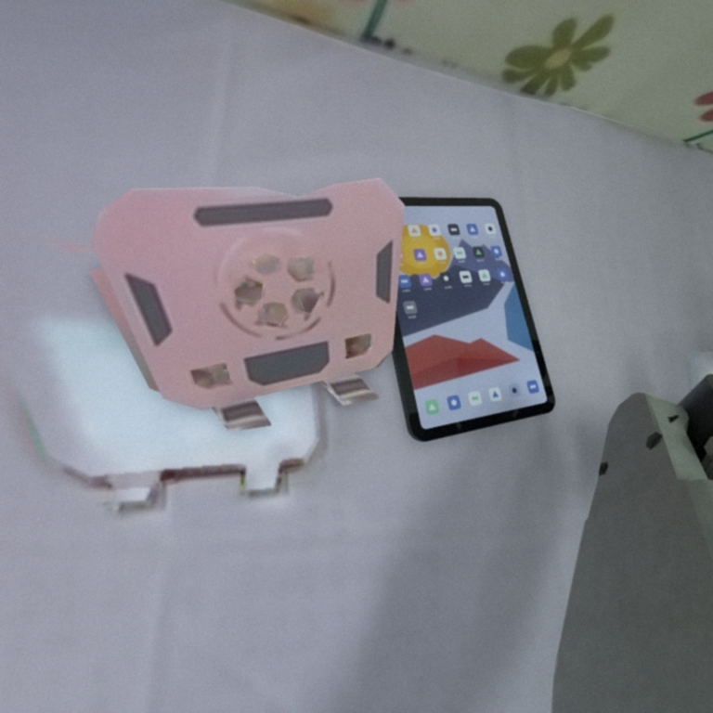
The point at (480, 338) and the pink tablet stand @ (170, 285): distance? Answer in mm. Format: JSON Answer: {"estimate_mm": 226}
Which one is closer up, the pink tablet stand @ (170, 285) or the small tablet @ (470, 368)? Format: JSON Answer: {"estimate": "pink tablet stand"}
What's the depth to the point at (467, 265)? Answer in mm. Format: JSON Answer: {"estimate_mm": 285}
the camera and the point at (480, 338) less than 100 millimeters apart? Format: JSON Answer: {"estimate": false}
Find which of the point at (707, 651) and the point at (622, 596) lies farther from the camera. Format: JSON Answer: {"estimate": "point at (622, 596)"}
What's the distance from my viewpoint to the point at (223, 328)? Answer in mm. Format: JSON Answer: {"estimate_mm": 180}
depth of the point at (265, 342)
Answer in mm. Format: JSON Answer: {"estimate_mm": 194}
